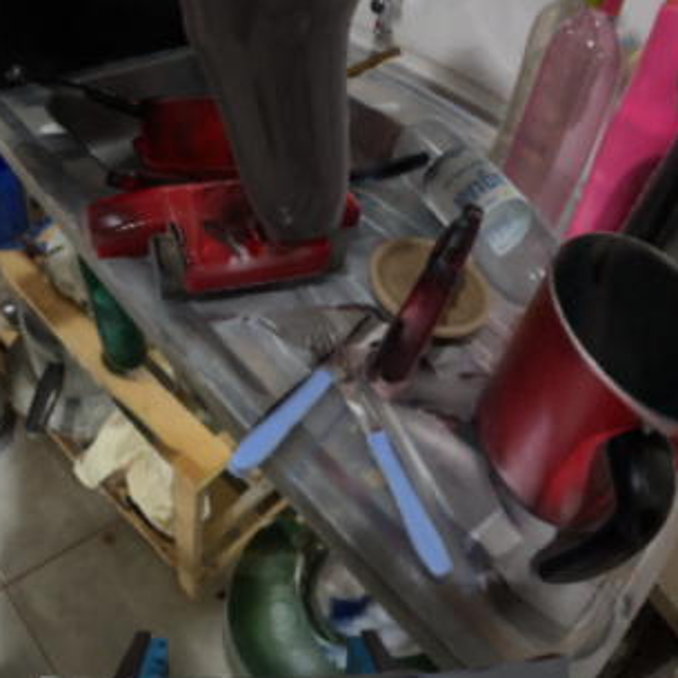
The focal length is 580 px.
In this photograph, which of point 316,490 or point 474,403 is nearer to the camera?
point 316,490

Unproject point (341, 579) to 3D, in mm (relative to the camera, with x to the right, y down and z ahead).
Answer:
(10, 308, 706)

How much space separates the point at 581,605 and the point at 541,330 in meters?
0.174

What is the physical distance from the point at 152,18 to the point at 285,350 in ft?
1.799

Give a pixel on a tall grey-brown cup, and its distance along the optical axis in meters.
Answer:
(285, 21), 0.276 meters

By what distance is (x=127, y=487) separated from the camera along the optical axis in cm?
90.0

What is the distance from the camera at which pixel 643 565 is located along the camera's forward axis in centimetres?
33.5

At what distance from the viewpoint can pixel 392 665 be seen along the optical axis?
106 mm

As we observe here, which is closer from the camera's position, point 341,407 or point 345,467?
point 345,467

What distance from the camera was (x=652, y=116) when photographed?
17.15 inches

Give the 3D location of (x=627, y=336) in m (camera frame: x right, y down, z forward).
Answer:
(0.214, -0.001, 0.393)

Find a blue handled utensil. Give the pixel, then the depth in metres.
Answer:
(399, 472), 0.346 metres

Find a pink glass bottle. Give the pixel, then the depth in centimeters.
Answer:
(592,56), 42.2 centimeters

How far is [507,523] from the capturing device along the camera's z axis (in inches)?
13.67

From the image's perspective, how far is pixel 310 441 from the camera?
358 mm

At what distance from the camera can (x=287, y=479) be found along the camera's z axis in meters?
0.337

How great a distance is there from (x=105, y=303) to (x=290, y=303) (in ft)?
0.918

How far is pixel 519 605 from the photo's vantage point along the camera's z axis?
0.311 m

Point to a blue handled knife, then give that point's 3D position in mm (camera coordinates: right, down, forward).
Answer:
(258, 439), at (-47, 59, 337)

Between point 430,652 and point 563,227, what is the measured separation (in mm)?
452

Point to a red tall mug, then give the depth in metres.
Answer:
(565, 445), 0.301 metres
